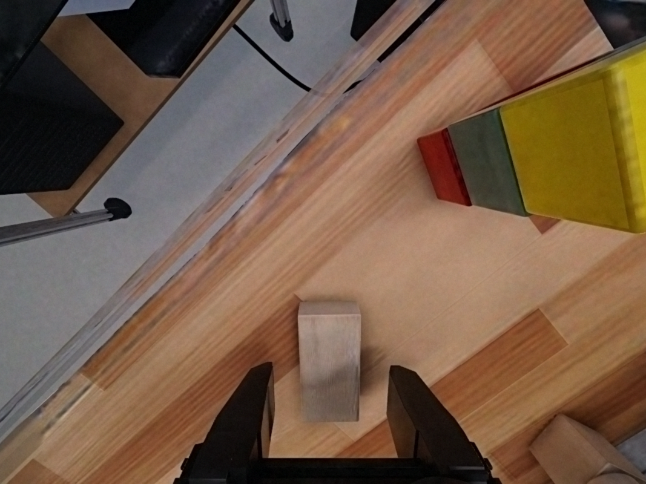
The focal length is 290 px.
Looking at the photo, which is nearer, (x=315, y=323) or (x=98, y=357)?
(x=315, y=323)

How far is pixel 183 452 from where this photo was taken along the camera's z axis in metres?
0.168

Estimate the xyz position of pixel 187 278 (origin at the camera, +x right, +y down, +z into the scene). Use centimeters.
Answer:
(-6.8, 1.8, 14.2)

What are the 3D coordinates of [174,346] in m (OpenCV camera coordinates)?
(-0.079, 0.055, 0.151)

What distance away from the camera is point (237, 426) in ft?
0.310

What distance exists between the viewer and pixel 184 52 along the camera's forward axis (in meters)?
0.135

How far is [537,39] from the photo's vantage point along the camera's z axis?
11.8cm

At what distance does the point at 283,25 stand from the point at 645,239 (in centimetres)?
58.3

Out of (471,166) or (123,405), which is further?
(123,405)

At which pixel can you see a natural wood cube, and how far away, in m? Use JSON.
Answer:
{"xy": [558, 444], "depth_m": 0.155}

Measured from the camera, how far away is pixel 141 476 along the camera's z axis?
0.172m

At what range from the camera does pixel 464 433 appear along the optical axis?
0.093 m

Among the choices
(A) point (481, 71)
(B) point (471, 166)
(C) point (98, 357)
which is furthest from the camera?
(C) point (98, 357)

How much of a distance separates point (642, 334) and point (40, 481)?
13.87 inches

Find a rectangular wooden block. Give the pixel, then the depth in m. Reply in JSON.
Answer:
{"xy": [340, 400], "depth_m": 0.141}

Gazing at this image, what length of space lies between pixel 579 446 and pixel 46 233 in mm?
668

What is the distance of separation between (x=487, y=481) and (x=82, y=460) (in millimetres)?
217

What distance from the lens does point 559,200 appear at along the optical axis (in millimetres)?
62

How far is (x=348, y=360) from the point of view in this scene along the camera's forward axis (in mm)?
136
